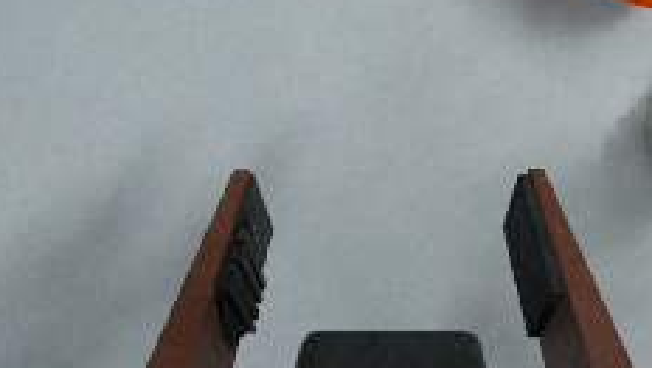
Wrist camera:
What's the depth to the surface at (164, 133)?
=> 31.3 centimeters
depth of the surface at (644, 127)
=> 32.7 centimeters
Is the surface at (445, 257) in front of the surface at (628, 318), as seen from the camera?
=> yep
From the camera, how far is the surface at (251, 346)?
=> 41.9 centimeters
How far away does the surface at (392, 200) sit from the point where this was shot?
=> 35.0 centimeters
